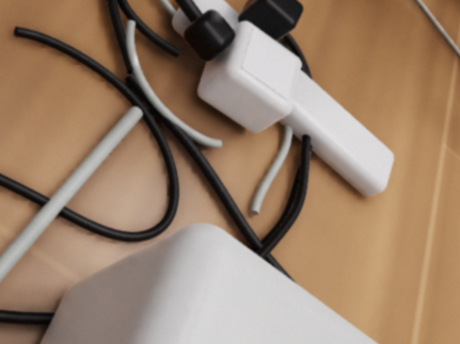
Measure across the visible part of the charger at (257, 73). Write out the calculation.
Actual size ≈ 7.4 cm
Edge pixels: (227, 116), (280, 43)
Size in the image = √((280 - 227)² + (116 - 43)²) = 90 px
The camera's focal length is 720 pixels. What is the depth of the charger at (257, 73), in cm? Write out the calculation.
Distance = focal length × actual size / size in the image = 720 × 7.4 / 90 = 59.2 cm
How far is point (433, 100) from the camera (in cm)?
79.3
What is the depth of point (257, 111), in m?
0.58
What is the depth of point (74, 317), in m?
0.41
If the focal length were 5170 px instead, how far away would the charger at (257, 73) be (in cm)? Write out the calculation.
Distance = focal length × actual size / size in the image = 5170 × 7.4 / 90 = 425.1 cm
